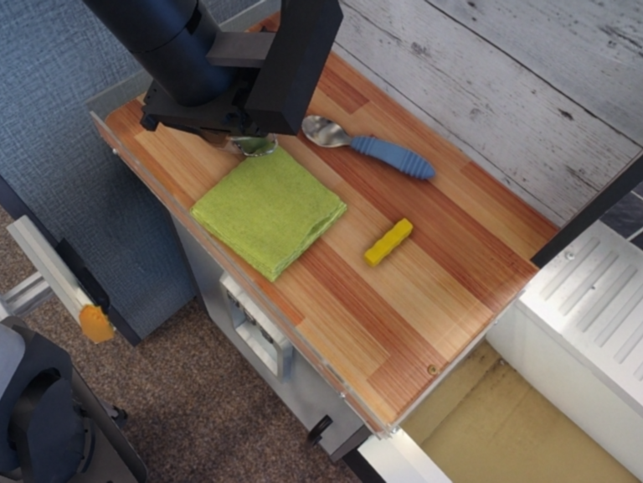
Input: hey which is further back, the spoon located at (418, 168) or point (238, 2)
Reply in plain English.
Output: Point (238, 2) is the farther one.
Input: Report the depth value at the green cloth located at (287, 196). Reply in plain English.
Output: It's 46.4 cm away.
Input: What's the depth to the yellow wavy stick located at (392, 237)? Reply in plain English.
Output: The depth is 45.0 cm.
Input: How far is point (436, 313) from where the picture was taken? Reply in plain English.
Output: Somewhere near 43.4 cm.
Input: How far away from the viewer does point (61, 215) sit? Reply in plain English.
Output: Close to 58.4 cm.
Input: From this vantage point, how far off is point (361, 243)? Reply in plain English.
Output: 45.8 cm or so.
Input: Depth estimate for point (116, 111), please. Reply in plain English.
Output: Depth: 50.6 cm.
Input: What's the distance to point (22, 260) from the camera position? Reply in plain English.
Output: The camera is 98.0 cm from point (22, 260).
